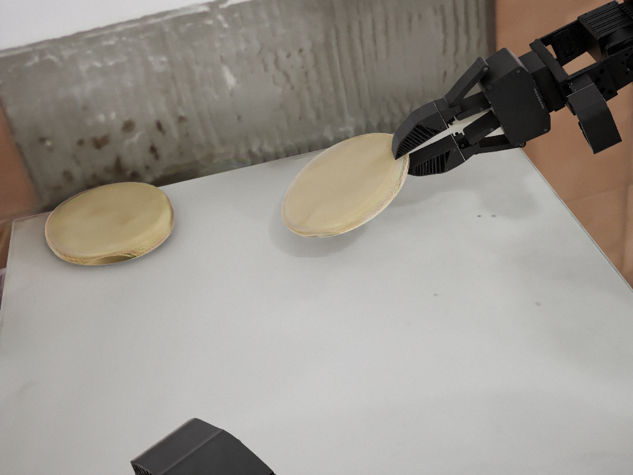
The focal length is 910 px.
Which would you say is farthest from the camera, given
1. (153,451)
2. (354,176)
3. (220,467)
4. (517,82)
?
(354,176)

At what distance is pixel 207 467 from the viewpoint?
0.985ft

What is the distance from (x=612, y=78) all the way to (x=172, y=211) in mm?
495

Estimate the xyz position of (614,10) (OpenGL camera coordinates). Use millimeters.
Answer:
(296, 225, -901)

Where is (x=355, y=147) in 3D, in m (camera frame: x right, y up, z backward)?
(0.043, 0.098, -0.984)

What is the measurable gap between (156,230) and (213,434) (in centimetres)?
71.1

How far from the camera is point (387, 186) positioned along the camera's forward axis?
35.26 inches

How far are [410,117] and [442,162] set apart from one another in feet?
0.201

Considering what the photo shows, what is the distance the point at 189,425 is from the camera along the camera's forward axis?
1.083ft

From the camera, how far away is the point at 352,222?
890 millimetres

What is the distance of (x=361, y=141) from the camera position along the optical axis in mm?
988

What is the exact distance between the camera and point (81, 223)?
3.406 feet

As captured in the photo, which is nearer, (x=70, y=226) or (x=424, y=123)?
(x=424, y=123)

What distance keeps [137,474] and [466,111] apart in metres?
0.647

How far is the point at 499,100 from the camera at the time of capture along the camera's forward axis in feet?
2.905

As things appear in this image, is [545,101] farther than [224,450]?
Yes

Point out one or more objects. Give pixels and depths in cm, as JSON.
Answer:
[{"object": "yellow dough disc", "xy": [369, 184], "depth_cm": 91.4}]

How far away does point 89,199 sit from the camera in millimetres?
1078
